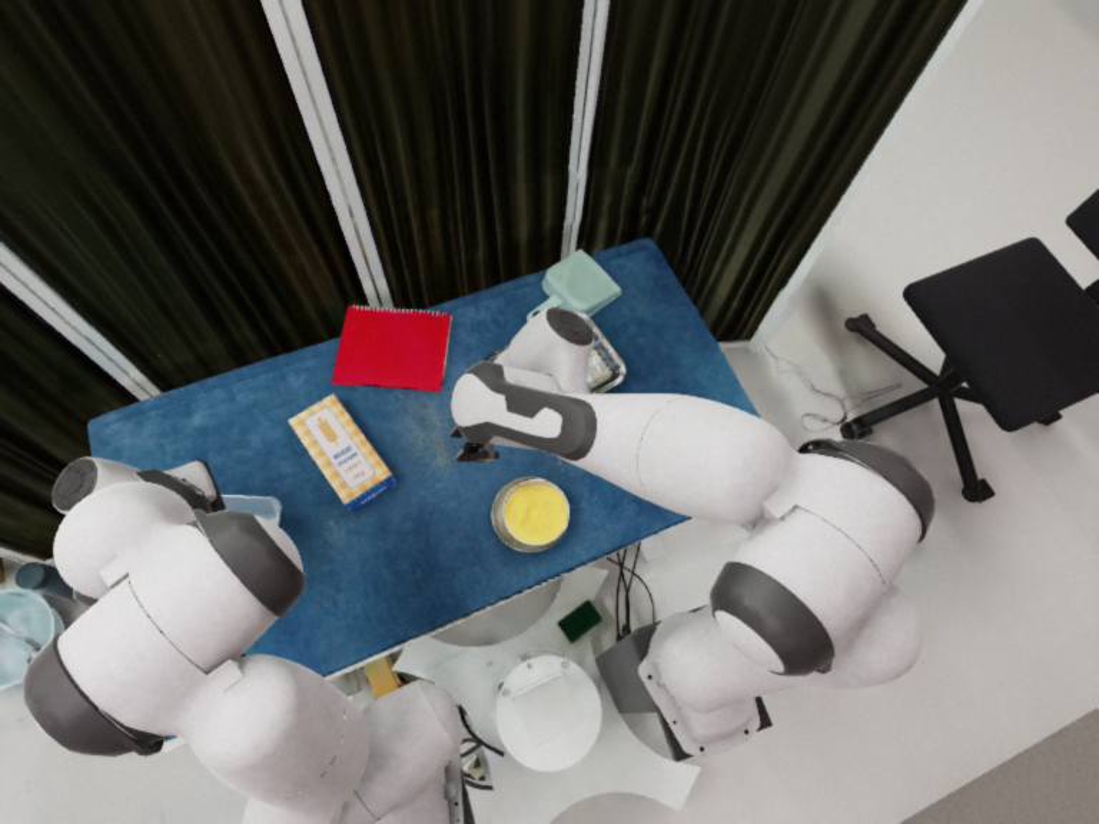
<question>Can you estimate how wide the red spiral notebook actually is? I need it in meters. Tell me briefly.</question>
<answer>Just about 0.22 m.</answer>
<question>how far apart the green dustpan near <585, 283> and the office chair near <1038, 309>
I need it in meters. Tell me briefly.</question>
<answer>Just about 1.26 m.</answer>
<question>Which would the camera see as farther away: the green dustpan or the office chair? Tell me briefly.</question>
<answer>the office chair</answer>
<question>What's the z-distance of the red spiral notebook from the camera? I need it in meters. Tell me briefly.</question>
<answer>Estimated at 1.38 m.</answer>
